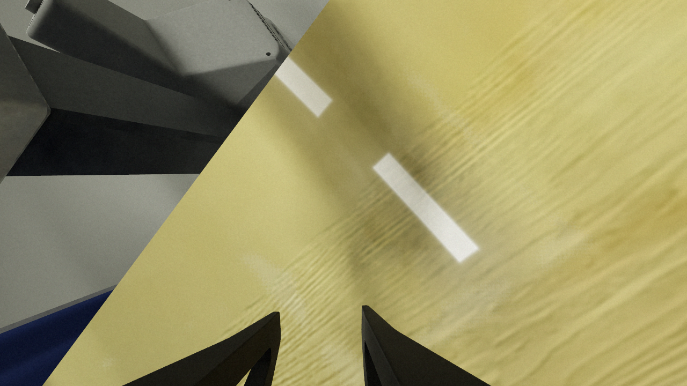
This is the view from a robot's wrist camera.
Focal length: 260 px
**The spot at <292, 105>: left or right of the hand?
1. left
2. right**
1

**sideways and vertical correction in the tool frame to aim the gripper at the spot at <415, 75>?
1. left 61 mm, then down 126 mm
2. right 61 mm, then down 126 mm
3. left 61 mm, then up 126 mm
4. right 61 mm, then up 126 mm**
4

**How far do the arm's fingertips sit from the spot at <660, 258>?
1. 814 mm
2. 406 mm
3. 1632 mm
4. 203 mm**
4

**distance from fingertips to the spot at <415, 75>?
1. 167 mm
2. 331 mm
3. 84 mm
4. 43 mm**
1

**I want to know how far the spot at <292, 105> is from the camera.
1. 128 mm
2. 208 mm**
2

